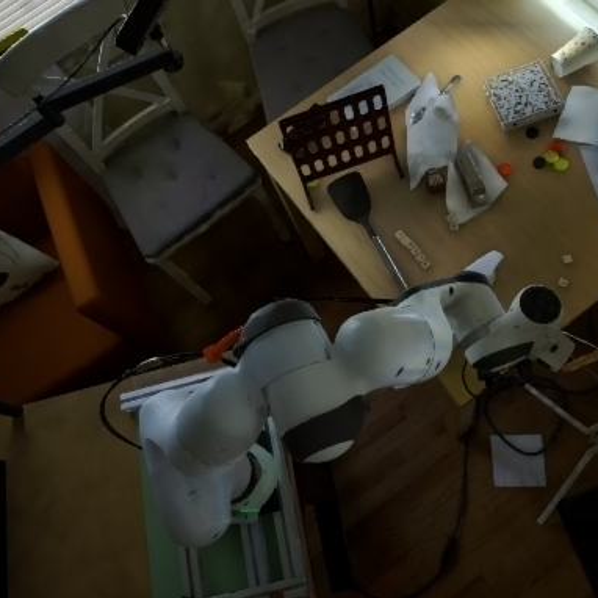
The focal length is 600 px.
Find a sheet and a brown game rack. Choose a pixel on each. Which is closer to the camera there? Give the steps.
Sheet: at (523, 467), depth ≈ 195.4 cm
Brown game rack: at (329, 132), depth ≈ 138.7 cm
Comparison: 138.7 < 195.4
Closer: brown game rack
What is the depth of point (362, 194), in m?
1.495
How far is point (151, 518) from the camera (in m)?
1.329
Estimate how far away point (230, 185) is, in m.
1.875
